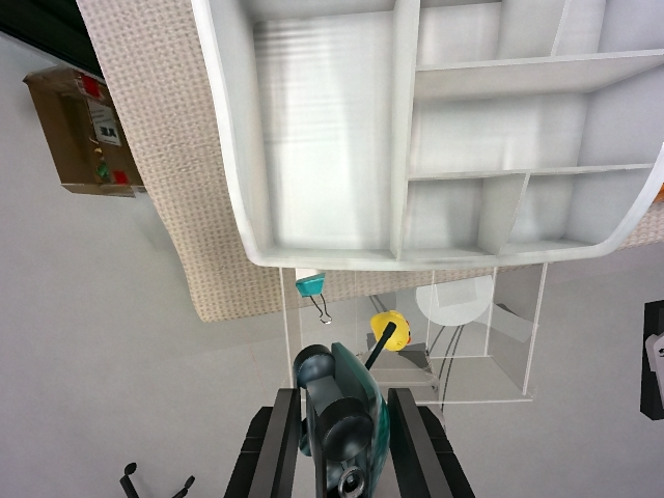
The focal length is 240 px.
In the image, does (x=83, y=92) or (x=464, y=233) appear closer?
(x=464, y=233)

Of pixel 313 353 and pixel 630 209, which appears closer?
pixel 313 353

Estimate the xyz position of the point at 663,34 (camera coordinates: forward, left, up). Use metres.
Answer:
(0.108, -0.149, 0.096)

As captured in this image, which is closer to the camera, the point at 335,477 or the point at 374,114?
the point at 335,477

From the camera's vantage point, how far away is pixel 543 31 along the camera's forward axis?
105 millimetres

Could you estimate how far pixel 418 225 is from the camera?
0.528 ft

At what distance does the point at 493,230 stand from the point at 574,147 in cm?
7.2

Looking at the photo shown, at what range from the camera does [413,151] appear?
151mm

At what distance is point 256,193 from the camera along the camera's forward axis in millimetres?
142

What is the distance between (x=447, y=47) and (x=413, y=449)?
0.622 ft

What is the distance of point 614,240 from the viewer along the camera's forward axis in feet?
0.43

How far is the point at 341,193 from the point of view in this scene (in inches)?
6.24

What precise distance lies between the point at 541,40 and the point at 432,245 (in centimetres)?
10.9

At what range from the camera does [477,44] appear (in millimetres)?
137

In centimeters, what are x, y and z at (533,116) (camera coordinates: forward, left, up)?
(14.4, -12.1, 7.9)

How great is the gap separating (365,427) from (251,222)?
0.11 metres

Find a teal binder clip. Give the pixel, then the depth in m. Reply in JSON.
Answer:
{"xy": [316, 283], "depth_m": 0.224}

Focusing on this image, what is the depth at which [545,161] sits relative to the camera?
149 mm
